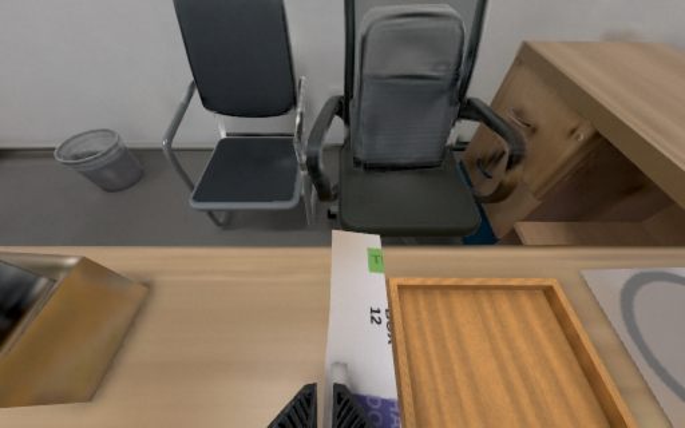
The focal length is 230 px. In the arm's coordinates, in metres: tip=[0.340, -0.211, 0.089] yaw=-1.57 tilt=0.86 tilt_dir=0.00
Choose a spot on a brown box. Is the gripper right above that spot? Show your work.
Brown box: pixel (102, 313)
Spot straight below the gripper: (339, 394)
Gap right in the picture ≈ -0.227 m
Gap up in the picture ≈ 0.061 m
Picture right, in the arm's axes = (cos(yaw), sin(yaw)) = (cos(-1.57), sin(-1.57)) = (0.001, -1.000)
Picture up, in the arm's axes = (-sin(yaw), cos(yaw)) = (1.000, 0.001)
Move = gap right · picture right + gap up · picture up = -0.227 · (0.001, -1.000) + 0.061 · (1.000, 0.001) = (0.061, 0.227) m
New position = tip + move = (0.340, -0.211) + (0.061, 0.227) = (0.401, 0.016) m
Length of the move = √(0.061² + 0.227²) = 0.235 m
Lined up (within 0.02 m)? 0.235 ≥ 0.02, so no
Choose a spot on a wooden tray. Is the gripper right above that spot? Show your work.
Wooden tray: pixel (606, 389)
Spot straight below the gripper: (339, 394)
Gap right in the picture ≈ 0.237 m
Gap up in the picture ≈ 0.004 m
Picture right, in the arm's axes = (cos(yaw), sin(yaw)) = (cos(-1.57), sin(-1.57)) = (0.001, -1.000)
Picture up, in the arm's axes = (-sin(yaw), cos(yaw)) = (1.000, 0.001)
Move = gap right · picture right + gap up · picture up = 0.237 · (0.001, -1.000) + 0.004 · (1.000, 0.001) = (0.004, -0.237) m
New position = tip + move = (0.340, -0.211) + (0.004, -0.237) = (0.344, -0.448) m
Length of the move = √(0.004² + (-0.237)²) = 0.237 m
Lined up (within 0.02 m)? 0.237 ≥ 0.02, so no
